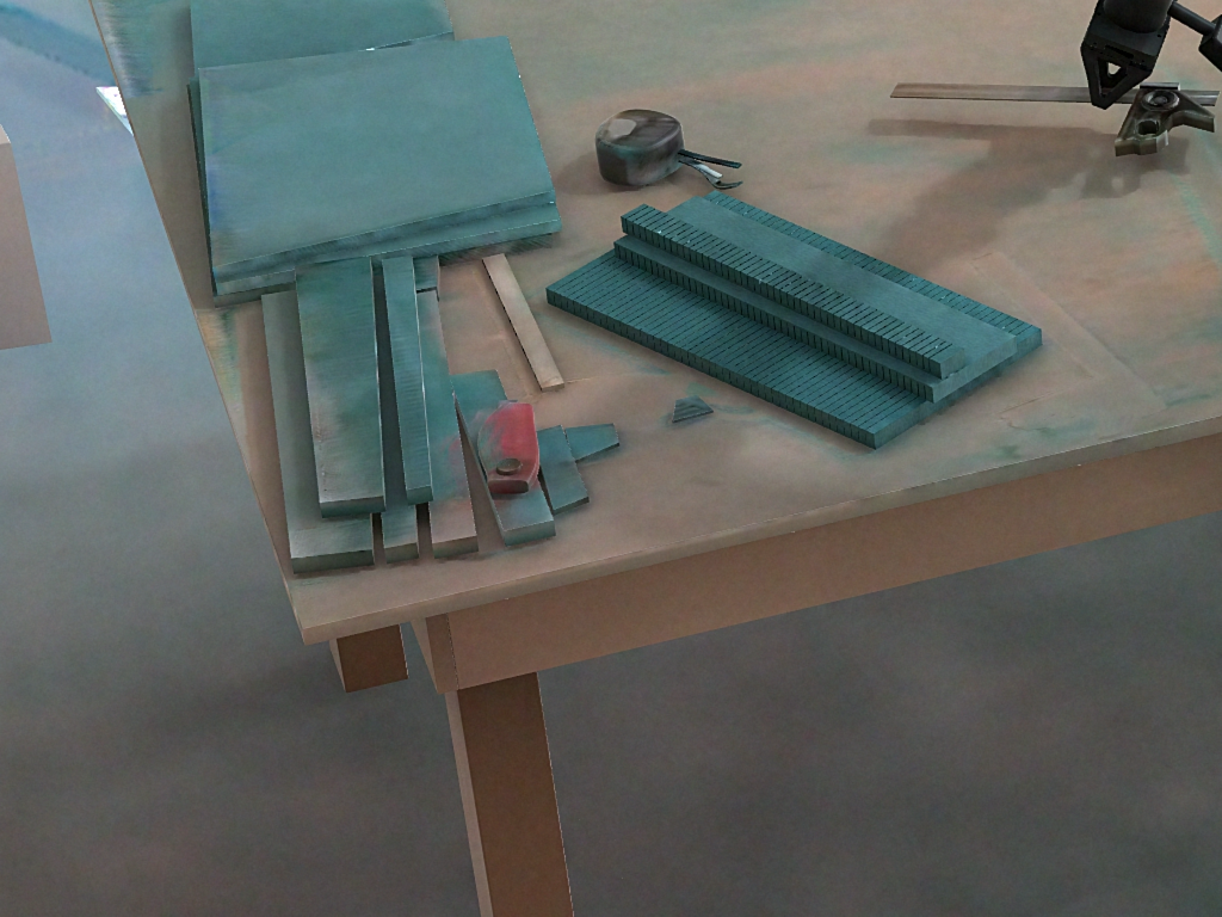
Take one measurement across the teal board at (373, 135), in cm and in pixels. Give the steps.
Real span ≈ 30.6 cm
Opposite edges: (206, 173), (527, 101)
Span in pixels = √((527 − 206)² + (173 − 101)²) = 329 px
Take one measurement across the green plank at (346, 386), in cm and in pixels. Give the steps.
Real span ≈ 6.0 cm
Opposite edges: (308, 391), (378, 383)
Span in pixels = √((378 − 308)² + (391 − 383)²) = 70 px
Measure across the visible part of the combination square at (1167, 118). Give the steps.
Real span ≈ 8.1 cm
Opposite edges: (1124, 119), (1215, 117)
Span in pixels = √((1215 − 1124)² + (119 − 117)²) = 91 px
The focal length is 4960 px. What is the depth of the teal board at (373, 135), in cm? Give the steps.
Depth = focal length × real span ÷ span in pixels = 4960 × 30.6 ÷ 329 = 461.3 cm
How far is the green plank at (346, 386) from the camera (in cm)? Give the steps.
Depth = focal length × real span ÷ span in pixels = 4960 × 6.0 ÷ 70 = 425.1 cm
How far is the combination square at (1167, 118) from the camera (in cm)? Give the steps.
Depth = focal length × real span ÷ span in pixels = 4960 × 8.1 ÷ 91 = 441.5 cm
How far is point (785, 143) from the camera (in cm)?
457.1
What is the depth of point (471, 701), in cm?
415.7
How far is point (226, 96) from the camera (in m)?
4.697
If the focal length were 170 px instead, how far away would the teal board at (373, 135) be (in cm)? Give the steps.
Depth = focal length × real span ÷ span in pixels = 170 × 30.6 ÷ 329 = 15.8 cm
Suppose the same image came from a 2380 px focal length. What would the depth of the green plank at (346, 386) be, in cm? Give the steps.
Depth = focal length × real span ÷ span in pixels = 2380 × 6.0 ÷ 70 = 204.0 cm
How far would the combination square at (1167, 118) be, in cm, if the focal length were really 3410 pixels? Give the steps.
Depth = focal length × real span ÷ span in pixels = 3410 × 8.1 ÷ 91 = 303.5 cm
